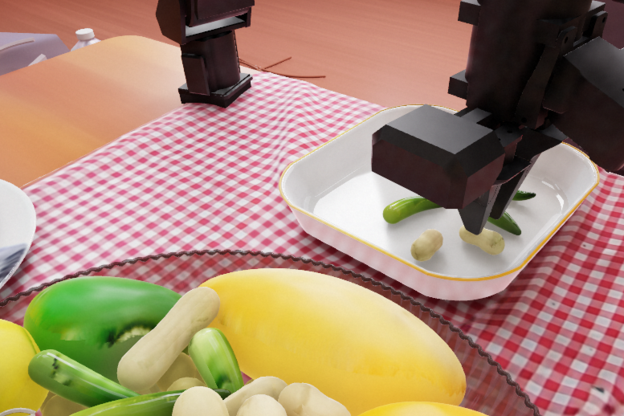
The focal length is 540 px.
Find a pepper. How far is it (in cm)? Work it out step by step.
Pixel: (228, 373)
Edges: (198, 370), (234, 353)
Span in the image = sqrt((234 - 198)**2 + (370 - 353)**2) = 40 px
Real span ~ 1.4 cm
Depth = focal length * real span / span in the image = 540 * 1.4 / 40 = 18.9 cm
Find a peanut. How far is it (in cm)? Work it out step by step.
Pixel: (144, 366)
Edges: (156, 326), (181, 351)
Span in the image = sqrt((181 - 156)**2 + (351 - 326)**2) = 35 px
Real span ~ 1.3 cm
Depth = focal length * real span / span in the image = 540 * 1.3 / 35 = 20.1 cm
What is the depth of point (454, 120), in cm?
28.3
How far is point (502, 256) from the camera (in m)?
0.389
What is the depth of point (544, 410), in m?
0.294
